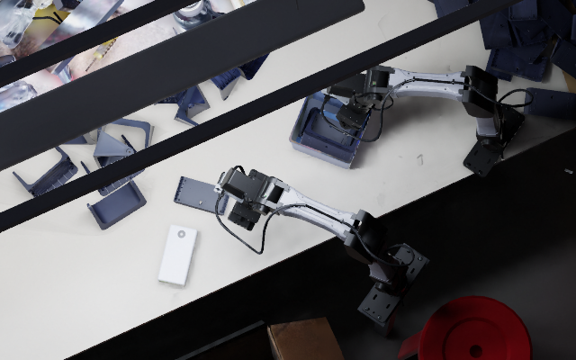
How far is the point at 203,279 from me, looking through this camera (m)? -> 4.04m
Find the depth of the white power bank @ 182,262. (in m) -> 4.02m
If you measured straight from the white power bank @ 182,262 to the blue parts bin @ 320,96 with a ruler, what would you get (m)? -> 0.56m
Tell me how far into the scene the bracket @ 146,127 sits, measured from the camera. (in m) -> 4.07m
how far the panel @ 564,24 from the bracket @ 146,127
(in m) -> 1.12m
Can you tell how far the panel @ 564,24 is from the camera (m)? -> 4.13m
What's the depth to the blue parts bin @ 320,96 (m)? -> 4.09m
